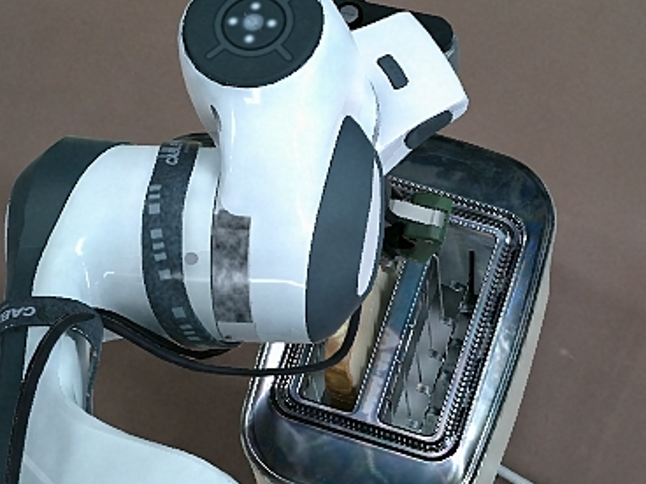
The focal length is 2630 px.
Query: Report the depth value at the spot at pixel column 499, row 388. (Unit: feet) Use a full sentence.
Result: In this image, the depth of the spot at pixel column 499, row 388 is roughly 5.4 feet.
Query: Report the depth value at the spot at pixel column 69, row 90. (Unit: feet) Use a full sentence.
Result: In this image, the depth of the spot at pixel column 69, row 90 is roughly 6.3 feet.
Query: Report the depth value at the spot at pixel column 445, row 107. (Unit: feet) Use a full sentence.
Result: In this image, the depth of the spot at pixel column 445, row 107 is roughly 4.6 feet.
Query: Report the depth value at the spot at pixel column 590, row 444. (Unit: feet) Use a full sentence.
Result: In this image, the depth of the spot at pixel column 590, row 444 is roughly 6.0 feet.
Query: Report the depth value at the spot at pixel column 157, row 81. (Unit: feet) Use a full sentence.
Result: In this image, the depth of the spot at pixel column 157, row 81 is roughly 6.3 feet.
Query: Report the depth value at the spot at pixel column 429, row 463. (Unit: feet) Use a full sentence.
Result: In this image, the depth of the spot at pixel column 429, row 463 is roughly 5.3 feet.
